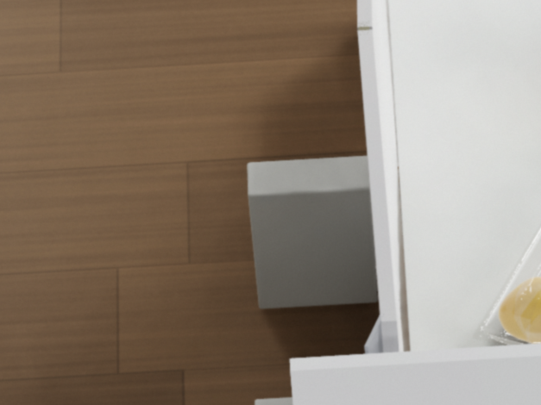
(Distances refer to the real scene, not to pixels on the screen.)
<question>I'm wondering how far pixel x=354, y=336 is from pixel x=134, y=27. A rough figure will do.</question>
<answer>2 ft</answer>
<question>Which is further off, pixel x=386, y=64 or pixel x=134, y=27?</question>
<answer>pixel x=134, y=27</answer>
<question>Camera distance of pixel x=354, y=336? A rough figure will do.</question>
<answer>18 ft</answer>
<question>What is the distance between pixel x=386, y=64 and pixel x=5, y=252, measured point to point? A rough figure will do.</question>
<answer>4 ft</answer>
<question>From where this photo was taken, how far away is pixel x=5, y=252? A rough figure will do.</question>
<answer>18 ft</answer>
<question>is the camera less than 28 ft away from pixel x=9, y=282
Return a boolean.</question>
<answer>true</answer>
